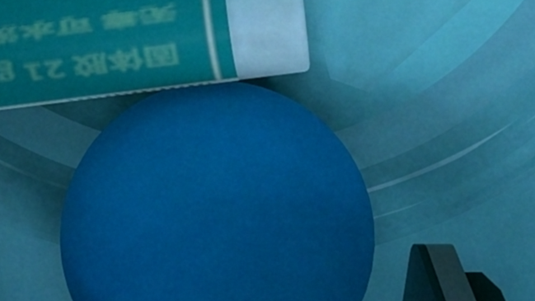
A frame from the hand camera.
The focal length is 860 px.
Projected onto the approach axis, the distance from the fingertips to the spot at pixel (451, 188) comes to 3.3 cm.
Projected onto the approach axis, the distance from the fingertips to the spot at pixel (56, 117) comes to 3.7 cm.
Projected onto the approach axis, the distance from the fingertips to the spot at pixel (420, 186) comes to 3.5 cm.
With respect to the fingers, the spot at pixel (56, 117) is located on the left.
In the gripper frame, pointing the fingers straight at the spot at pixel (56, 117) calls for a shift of 3.2 cm left and 1.3 cm up.
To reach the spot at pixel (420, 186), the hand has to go right.
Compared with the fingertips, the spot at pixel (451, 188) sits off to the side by 5.8 cm right.
